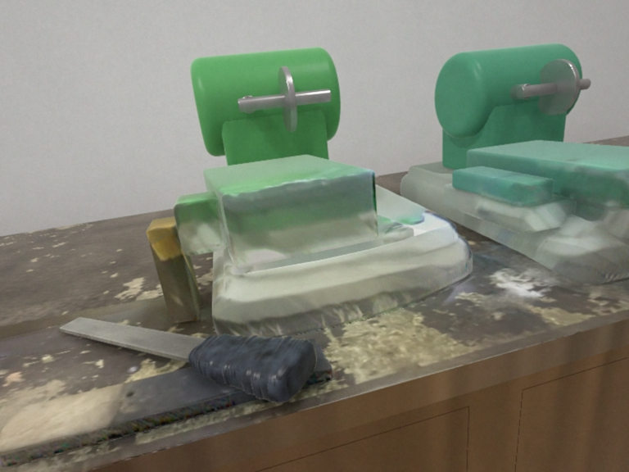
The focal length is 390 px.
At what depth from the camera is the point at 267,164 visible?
1.188ft

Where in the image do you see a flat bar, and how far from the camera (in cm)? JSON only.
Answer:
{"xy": [163, 396], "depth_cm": 22.2}

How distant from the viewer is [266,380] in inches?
7.71

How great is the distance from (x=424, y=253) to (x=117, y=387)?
0.766 feet

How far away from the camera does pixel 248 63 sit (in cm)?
39.1

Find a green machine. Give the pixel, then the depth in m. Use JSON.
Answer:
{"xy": [522, 96], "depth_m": 0.432}

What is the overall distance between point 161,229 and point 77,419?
130 mm

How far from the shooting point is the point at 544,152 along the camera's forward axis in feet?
1.192

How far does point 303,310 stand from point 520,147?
0.969ft

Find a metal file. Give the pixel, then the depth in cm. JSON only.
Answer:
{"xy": [276, 365], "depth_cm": 20.1}

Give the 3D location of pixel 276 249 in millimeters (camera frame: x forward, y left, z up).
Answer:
(276, 27, -10)

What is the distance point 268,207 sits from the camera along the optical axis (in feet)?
0.872

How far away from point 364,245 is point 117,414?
7.73 inches

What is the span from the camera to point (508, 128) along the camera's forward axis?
0.467 metres

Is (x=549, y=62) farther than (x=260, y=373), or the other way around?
(x=549, y=62)

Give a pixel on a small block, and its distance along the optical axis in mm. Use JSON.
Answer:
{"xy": [184, 298], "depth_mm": 307}

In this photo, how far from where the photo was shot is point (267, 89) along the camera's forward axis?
15.28 inches

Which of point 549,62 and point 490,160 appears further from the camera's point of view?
point 549,62

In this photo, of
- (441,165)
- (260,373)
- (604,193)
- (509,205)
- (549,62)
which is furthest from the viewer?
(441,165)

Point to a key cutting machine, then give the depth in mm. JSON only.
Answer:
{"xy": [284, 229], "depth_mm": 274}

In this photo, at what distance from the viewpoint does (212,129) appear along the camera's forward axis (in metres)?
0.390

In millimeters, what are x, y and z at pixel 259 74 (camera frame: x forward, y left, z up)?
(388, 55, 161)
